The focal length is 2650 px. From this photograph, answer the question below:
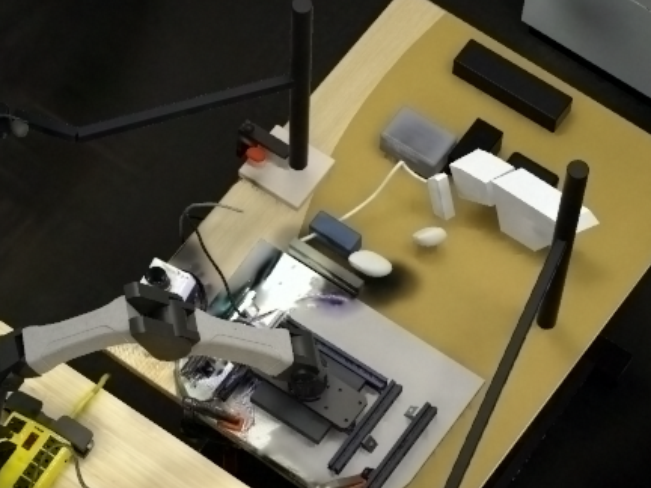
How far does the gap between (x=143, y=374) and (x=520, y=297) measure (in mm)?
662

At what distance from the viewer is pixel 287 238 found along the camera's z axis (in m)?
4.61

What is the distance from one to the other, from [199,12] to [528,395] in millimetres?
1694

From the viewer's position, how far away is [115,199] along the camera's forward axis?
5.62 meters

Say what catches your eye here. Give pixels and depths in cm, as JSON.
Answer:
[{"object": "long black block", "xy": [540, 103], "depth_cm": 470.8}, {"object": "blue box", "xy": [344, 237], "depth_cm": 456.7}]

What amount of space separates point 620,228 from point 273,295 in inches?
24.51

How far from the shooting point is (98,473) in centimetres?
437.4

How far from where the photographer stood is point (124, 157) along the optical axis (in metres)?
5.67

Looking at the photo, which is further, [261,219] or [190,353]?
[261,219]

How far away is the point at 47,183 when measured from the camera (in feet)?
18.48

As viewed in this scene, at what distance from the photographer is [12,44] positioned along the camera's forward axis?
19.038 feet

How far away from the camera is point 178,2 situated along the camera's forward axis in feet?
19.24

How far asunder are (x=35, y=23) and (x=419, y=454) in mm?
1834

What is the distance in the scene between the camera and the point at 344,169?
4.69 m

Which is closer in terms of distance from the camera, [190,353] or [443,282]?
[190,353]

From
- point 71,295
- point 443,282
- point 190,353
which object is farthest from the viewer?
point 71,295

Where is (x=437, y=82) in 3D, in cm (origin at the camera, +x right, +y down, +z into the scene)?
(20.2, -29.2, 478.1)

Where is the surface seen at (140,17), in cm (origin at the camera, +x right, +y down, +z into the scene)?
(-40.7, -50.0, 584.4)
